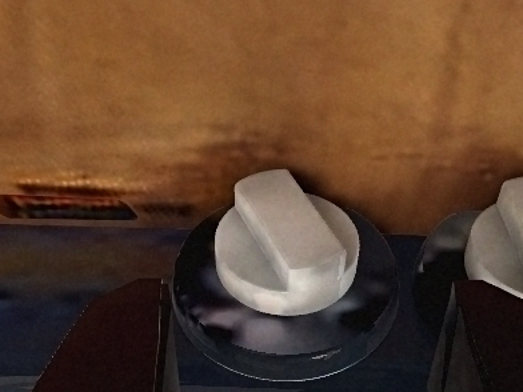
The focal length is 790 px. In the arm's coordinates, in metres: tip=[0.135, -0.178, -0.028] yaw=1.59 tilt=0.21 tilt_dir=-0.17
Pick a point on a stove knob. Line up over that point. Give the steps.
Stove knob: pixel (262, 267)
Where the gripper would land: (308, 148)
Gap right in the picture ~ -0.008 m
Gap up in the picture ~ -0.008 m
Picture right, in the arm's axes = (cos(yaw), sin(yaw)) = (cos(1.59), sin(1.59)) = (-0.019, 1.000)
Picture up, in the arm's axes = (-sin(yaw), cos(yaw)) = (-1.000, -0.019)
Move = gap right * picture right + gap up * picture up = -0.008 * (-0.019, 1.000) + (-0.008) * (-1.000, -0.019) = (0.008, -0.008) m
Target = tip + move = (0.135, -0.178) + (0.008, -0.008) = (0.143, -0.186) m
Distance to move = sqrt(0.008**2 + (-0.008)**2) = 0.011 m
Already lined up (within 0.02 m)? 0.011 < 0.02, so yes
